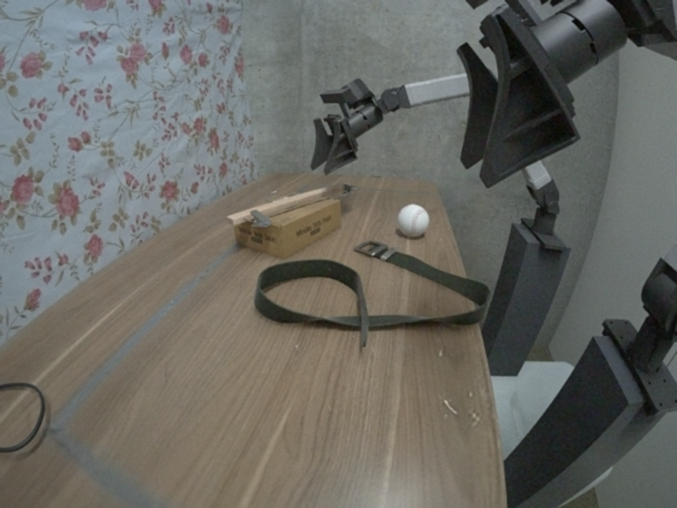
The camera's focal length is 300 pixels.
From the camera, how far is the white baseball near [412, 216]? Around 62 cm
Determine whether the point at [391, 212] is positioned at a distance of less than 100 cm from the camera. Yes
Can you estimate how far the white baseball near [412, 216] is from the wooden hanger near [278, 204]? Around 28 cm
